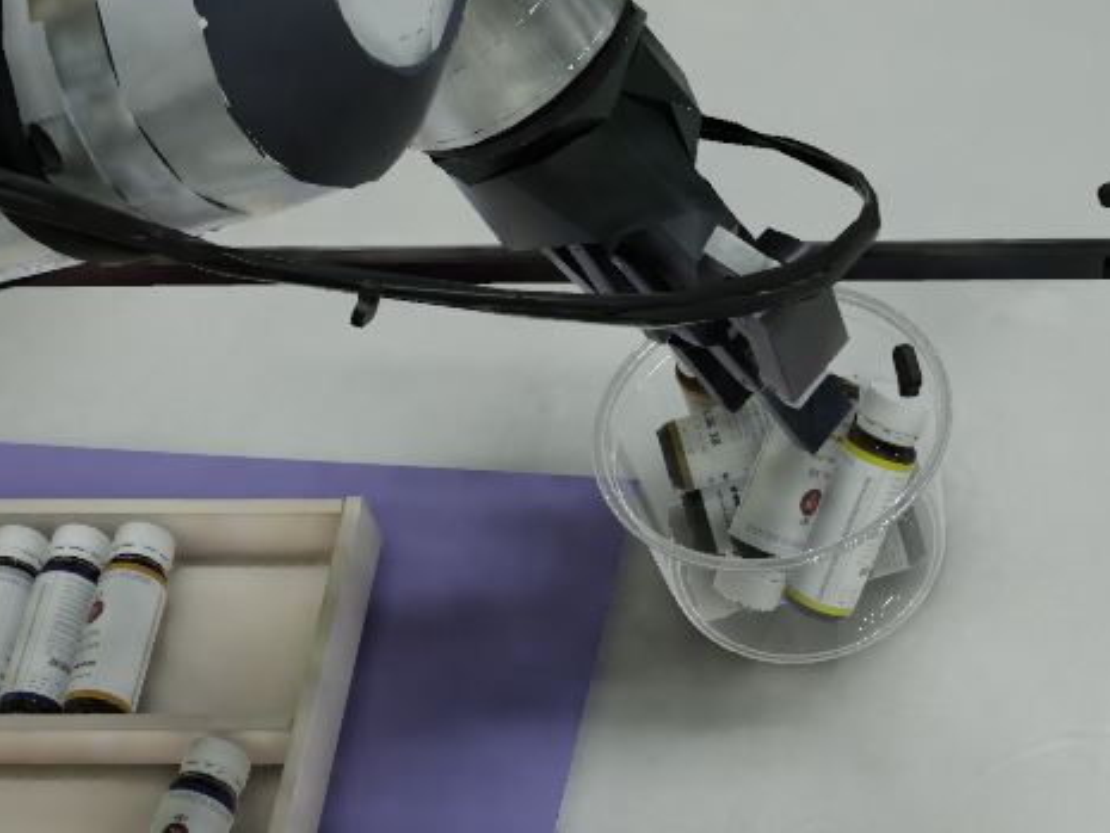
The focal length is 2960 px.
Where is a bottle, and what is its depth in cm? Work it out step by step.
Location: (106, 674)
Edges: (83, 629), (152, 649)
Size in pixels = sqrt((152 - 83)^2 + (649 - 629)^2) = 72 px
Real size ≈ 2.5 cm
Depth = focal length * real size / size in pixels = 2960 * 2.5 / 72 = 102.8 cm
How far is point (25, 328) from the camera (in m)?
1.154
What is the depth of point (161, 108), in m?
0.667
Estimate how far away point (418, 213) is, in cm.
114.6
